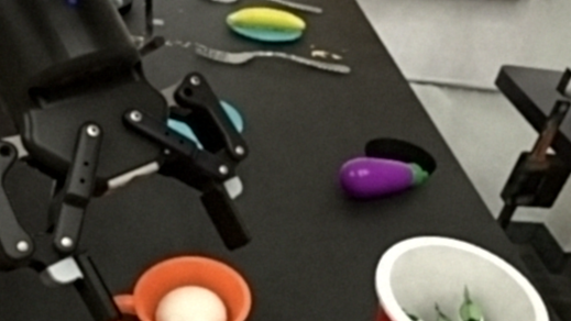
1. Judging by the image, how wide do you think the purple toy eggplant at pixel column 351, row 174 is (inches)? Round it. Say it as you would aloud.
one inch
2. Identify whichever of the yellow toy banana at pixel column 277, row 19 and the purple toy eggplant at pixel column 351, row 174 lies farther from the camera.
the yellow toy banana
